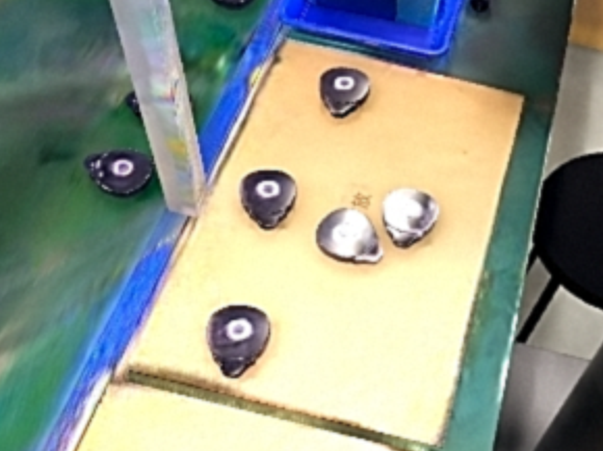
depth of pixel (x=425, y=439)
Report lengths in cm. 79.1 centimeters
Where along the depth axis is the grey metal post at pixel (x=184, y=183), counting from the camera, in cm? 92.5 centimeters
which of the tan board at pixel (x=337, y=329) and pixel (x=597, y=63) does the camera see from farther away Pixel (x=597, y=63)
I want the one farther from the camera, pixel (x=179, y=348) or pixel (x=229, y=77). Pixel (x=229, y=77)
